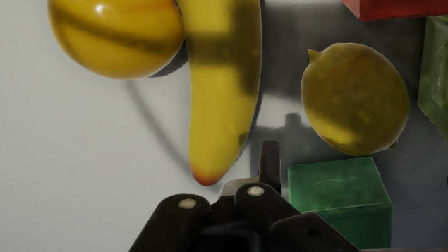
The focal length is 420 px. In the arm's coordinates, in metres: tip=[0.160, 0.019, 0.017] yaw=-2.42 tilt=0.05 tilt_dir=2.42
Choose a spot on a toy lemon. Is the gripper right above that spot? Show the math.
Toy lemon: at (370, 109)
Spot straight below the gripper: (349, 121)
Offset right in the image ~ 0.010 m
Offset up in the image ~ 0.006 m
Image right, in the arm's axes = (cos(yaw), sin(yaw)) = (cos(-2.42), sin(-2.42)) = (-0.751, -0.661)
Image up, in the arm's axes = (-sin(yaw), cos(yaw)) = (0.661, -0.751)
Move = offset right * image right + offset up * image up = 0.010 * (-0.751, -0.661) + 0.006 * (0.661, -0.751) = (-0.004, -0.011) m
Target = tip + move = (0.160, 0.019) + (-0.004, -0.011) = (0.156, 0.008) m
Length of the move = sqrt((-0.004)**2 + (-0.011)**2) = 0.012 m
Lined up (within 0.02 m)? 0.012 < 0.02, so yes
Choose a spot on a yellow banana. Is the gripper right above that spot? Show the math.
Yellow banana: at (235, 61)
Spot straight below the gripper: (349, 121)
Offset right in the image ~ -0.053 m
Offset up in the image ~ 0.025 m
Image right, in the arm's axes = (cos(yaw), sin(yaw)) = (cos(-2.42), sin(-2.42)) = (-0.751, -0.661)
Image up, in the arm's axes = (-sin(yaw), cos(yaw)) = (0.661, -0.751)
Move = offset right * image right + offset up * image up = -0.053 * (-0.751, -0.661) + 0.025 * (0.661, -0.751) = (0.056, 0.016) m
Target = tip + move = (0.160, 0.019) + (0.056, 0.016) = (0.216, 0.035) m
Length of the move = sqrt(0.056**2 + 0.016**2) = 0.058 m
Lined up (within 0.02 m)? 0.058 >= 0.02, so no
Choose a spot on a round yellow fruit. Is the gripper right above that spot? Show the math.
Round yellow fruit: at (107, 32)
Spot straight below the gripper: (349, 121)
Offset right in the image ~ -0.105 m
Offset up in the image ~ 0.043 m
Image right, in the arm's axes = (cos(yaw), sin(yaw)) = (cos(-2.42), sin(-2.42)) = (-0.751, -0.661)
Image up, in the arm's axes = (-sin(yaw), cos(yaw)) = (0.661, -0.751)
Move = offset right * image right + offset up * image up = -0.105 * (-0.751, -0.661) + 0.043 * (0.661, -0.751) = (0.107, 0.037) m
Target = tip + move = (0.160, 0.019) + (0.107, 0.037) = (0.267, 0.056) m
Length of the move = sqrt(0.107**2 + 0.037**2) = 0.113 m
Lined up (within 0.02 m)? 0.113 >= 0.02, so no
